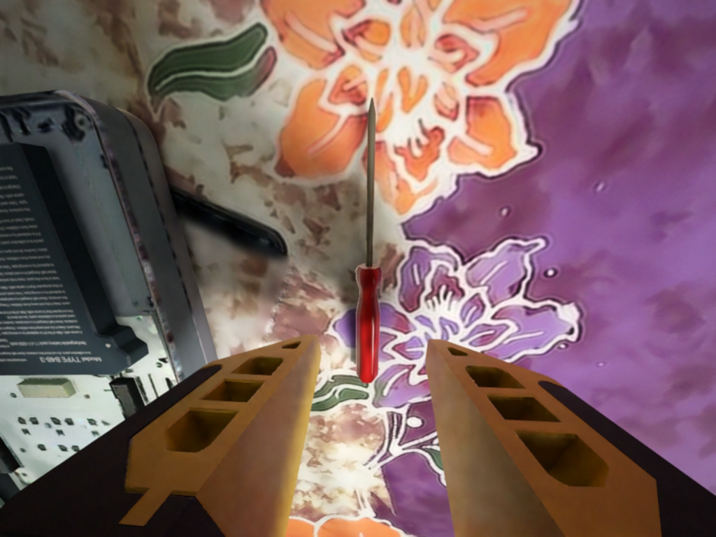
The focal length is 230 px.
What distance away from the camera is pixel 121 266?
0.09 meters

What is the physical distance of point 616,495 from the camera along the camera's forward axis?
1.29 inches

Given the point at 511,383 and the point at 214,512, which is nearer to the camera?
the point at 214,512

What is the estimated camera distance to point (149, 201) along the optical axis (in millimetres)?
89

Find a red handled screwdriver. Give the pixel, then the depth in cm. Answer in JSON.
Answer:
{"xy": [368, 359], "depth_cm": 10.7}

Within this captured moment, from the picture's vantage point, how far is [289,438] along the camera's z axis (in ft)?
0.22

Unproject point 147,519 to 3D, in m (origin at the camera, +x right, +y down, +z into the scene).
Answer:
(-0.027, 0.032, 0.030)

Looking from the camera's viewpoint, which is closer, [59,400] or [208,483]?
[208,483]

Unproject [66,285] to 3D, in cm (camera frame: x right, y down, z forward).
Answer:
(-10.4, 0.6, 8.4)

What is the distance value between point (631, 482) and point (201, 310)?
0.14 metres

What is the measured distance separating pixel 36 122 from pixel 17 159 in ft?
0.05

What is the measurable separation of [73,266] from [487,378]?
5.66 inches

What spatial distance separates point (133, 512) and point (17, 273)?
111 millimetres

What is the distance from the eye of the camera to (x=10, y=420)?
119 mm

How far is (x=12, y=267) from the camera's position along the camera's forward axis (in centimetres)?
8.3

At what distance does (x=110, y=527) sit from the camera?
1.14 inches

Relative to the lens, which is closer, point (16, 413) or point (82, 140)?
point (82, 140)

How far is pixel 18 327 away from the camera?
0.09 metres
